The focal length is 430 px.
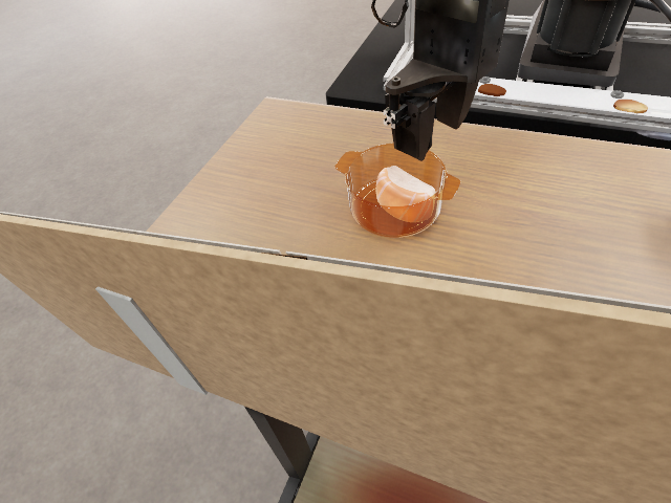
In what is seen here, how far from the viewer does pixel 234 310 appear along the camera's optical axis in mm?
186

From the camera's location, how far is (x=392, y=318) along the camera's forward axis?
14.1 cm

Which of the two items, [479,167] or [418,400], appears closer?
[418,400]

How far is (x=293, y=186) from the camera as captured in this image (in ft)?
1.388

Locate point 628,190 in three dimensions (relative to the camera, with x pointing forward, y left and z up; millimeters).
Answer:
(377, -255, 53)

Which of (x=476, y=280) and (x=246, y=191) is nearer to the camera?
(x=476, y=280)

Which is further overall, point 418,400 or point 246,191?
point 246,191

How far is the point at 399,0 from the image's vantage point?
0.797m

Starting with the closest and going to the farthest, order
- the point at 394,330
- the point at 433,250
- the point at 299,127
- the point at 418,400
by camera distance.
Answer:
1. the point at 394,330
2. the point at 418,400
3. the point at 433,250
4. the point at 299,127

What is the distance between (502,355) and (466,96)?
9.45 inches

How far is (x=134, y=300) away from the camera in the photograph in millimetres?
225

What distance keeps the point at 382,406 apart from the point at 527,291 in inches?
4.41

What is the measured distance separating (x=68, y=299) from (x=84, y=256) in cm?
8.6

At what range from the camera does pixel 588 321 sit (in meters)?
0.107

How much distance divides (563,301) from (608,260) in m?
0.269

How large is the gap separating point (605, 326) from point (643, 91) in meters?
0.578

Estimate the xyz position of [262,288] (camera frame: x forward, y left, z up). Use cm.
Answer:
(16.0, 2.7, -1.4)

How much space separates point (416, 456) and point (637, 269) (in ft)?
0.731

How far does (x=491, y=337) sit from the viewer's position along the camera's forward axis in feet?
0.420

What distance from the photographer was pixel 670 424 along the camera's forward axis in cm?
12.6

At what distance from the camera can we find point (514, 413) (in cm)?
15.8

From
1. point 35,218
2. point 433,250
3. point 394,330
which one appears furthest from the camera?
point 433,250

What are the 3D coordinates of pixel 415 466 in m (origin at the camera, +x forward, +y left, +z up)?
(0.256, -0.047, -0.127)
